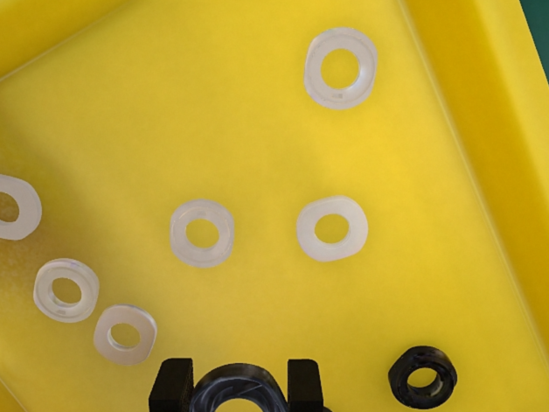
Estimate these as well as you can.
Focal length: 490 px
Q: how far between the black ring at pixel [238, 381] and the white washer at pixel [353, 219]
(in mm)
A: About 79 millimeters.
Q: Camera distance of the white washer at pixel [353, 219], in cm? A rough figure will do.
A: 18 centimeters, roughly.
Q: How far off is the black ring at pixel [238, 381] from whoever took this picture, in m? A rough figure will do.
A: Looks like 0.13 meters.
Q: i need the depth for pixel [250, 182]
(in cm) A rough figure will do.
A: It's roughly 18 centimeters from the lens.
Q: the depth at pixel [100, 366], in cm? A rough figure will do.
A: Somewhere near 21 centimeters.
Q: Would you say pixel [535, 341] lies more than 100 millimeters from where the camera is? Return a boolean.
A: true
